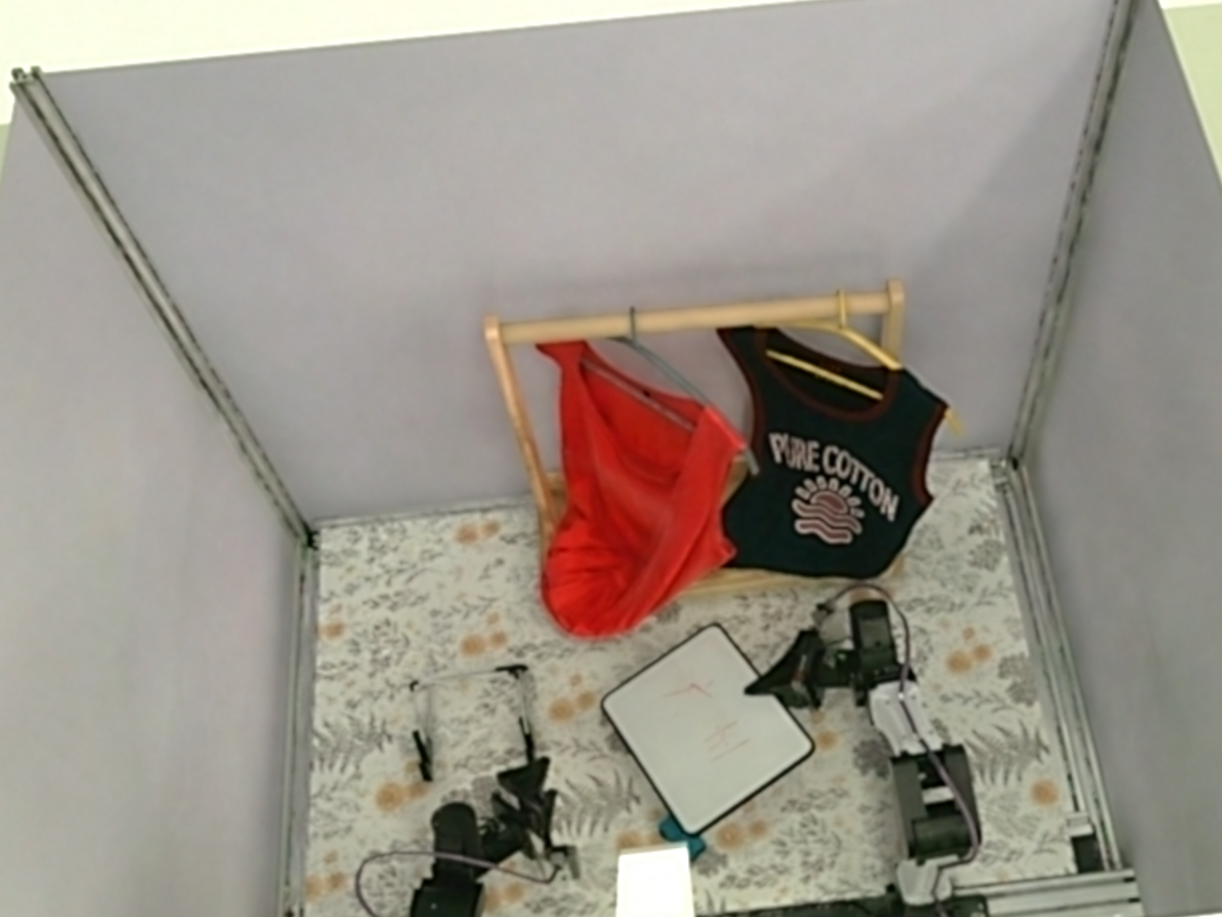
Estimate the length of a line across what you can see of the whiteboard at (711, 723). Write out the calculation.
Real span ≈ 18.4 cm
Edges: (642, 772), (751, 696)
Span in pixels = √((751 - 642)² + (772 - 696)²) = 133 px
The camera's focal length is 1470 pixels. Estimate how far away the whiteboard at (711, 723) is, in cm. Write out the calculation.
Distance from the camera = focal length × real span / span in pixels = 1470 × 18.4 / 133 = 203.4 cm
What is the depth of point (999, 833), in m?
2.132
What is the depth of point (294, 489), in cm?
235.3
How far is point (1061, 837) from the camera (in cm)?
212.6
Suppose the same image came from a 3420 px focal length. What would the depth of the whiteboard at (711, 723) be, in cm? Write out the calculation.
Distance from the camera = focal length × real span / span in pixels = 3420 × 18.4 / 133 = 473.1 cm
